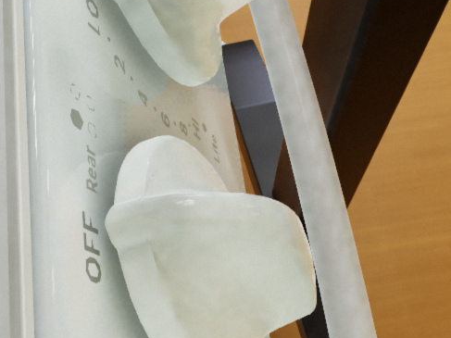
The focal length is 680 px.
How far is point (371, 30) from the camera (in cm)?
46.6
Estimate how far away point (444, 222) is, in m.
1.096
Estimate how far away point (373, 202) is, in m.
1.098
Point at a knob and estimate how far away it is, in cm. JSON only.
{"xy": [198, 301], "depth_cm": 11.7}
